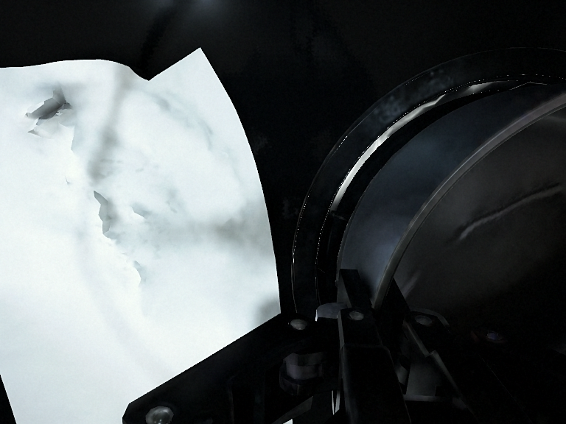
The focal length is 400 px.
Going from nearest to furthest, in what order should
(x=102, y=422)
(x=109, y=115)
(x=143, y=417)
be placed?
(x=143, y=417) < (x=109, y=115) < (x=102, y=422)

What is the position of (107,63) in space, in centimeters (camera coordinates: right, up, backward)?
(-8.1, 6.8, -18.2)

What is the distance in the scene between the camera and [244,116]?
0.662 ft

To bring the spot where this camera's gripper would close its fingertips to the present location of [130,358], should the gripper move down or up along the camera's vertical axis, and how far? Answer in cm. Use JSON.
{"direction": "down", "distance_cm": 4.9}

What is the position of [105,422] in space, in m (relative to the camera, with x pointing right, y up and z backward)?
(-0.107, -0.128, -0.240)

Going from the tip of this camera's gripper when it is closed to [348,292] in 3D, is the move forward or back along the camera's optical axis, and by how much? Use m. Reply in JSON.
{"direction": "back", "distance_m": 0.025}

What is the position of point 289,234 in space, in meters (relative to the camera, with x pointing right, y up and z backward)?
(0.003, -0.012, -0.219)

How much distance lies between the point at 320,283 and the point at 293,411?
12.0cm

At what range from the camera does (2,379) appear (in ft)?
0.752

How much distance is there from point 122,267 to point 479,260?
0.623 ft

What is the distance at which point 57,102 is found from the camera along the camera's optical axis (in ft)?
0.617

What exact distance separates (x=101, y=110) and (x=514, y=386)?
0.666 ft

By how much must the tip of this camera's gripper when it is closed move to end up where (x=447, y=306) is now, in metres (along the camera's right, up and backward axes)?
(0.058, -0.019, -0.053)

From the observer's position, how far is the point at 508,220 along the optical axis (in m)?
0.209

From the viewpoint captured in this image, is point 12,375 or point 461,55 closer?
point 461,55

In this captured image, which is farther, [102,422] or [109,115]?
[102,422]

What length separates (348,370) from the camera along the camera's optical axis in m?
0.090

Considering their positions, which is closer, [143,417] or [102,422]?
[143,417]

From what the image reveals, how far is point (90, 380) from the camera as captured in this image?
231 millimetres

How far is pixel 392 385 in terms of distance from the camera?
0.086m

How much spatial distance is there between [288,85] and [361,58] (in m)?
0.039

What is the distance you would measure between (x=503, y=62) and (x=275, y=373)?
0.600 feet

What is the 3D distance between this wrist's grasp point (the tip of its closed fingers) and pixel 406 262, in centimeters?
5.6

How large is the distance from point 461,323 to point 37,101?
0.802ft

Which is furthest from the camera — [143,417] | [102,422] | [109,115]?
[102,422]

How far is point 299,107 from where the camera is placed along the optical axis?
7.95 inches

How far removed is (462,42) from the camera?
0.198m
